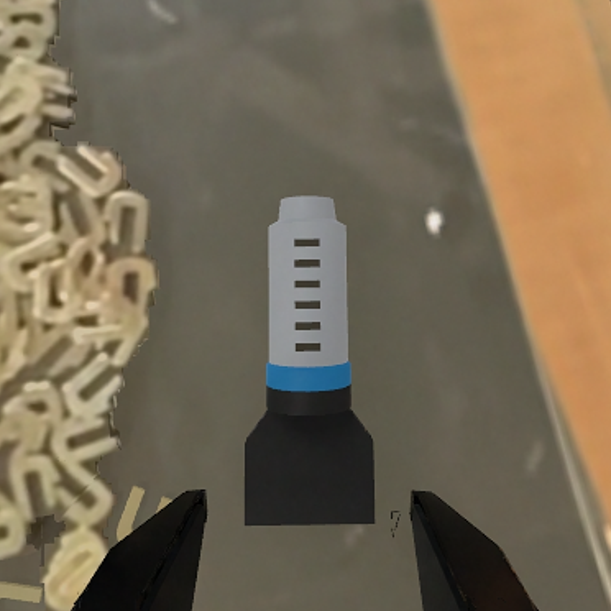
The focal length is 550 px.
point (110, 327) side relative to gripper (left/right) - Left
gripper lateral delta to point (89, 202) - 0.04 m to the left
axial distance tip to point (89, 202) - 0.03 m
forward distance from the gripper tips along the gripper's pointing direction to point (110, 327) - 0.02 m
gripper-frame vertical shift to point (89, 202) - 0.04 m up
